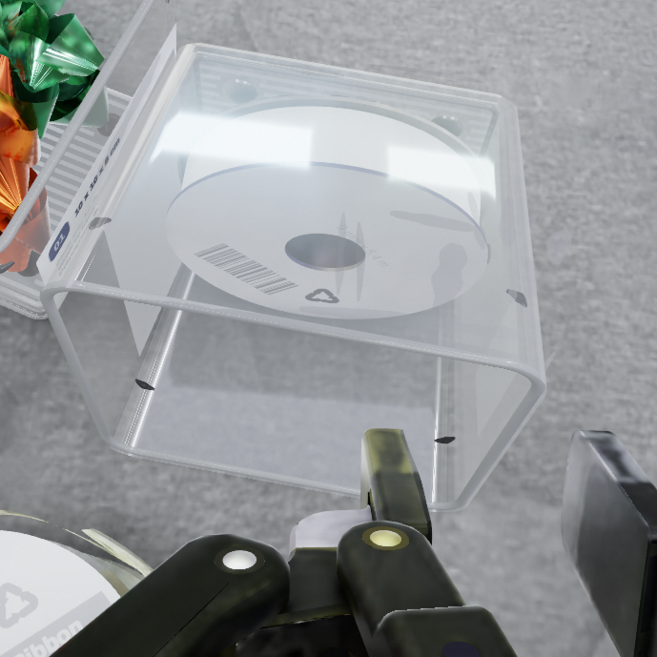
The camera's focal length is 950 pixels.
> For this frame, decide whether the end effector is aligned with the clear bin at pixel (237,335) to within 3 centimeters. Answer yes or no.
no
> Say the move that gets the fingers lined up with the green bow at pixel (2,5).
left 11.1 centimeters, up 8.5 centimeters
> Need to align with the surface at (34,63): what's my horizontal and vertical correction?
left 10.3 centimeters, up 7.0 centimeters
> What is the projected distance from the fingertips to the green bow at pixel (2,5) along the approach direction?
10.9 centimeters
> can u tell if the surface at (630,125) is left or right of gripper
right
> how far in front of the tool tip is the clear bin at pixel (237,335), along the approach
11.4 centimeters
